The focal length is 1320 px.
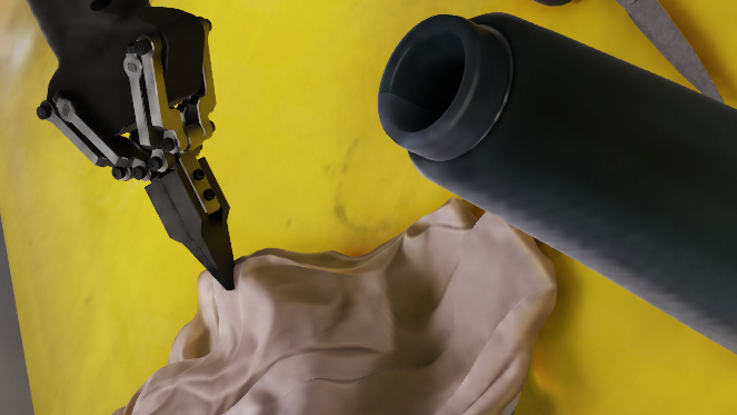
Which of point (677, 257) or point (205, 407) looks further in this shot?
point (205, 407)

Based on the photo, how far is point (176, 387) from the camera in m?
0.588

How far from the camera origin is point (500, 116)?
321 millimetres

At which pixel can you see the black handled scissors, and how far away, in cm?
[665, 35], 50.2 cm

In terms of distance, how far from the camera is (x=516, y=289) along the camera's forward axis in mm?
519

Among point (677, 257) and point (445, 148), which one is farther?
point (677, 257)

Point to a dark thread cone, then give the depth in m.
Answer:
(528, 126), 0.321 m

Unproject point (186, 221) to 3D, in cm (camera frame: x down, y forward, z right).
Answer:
(0.6, 59.1, -8.2)

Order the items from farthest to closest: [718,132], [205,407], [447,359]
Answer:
1. [205,407]
2. [447,359]
3. [718,132]

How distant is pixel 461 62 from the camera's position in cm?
34.7

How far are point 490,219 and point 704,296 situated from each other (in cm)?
16.2

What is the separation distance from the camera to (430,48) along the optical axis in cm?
34.1

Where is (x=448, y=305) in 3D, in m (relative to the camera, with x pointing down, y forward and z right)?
(0.041, 0.549, 0.033)

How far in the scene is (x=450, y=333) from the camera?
543mm

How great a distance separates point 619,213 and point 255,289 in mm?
262

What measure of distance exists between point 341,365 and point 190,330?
0.537 ft

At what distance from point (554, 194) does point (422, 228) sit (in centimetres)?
24.2

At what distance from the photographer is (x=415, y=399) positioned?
0.524m

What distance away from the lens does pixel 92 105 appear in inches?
23.56
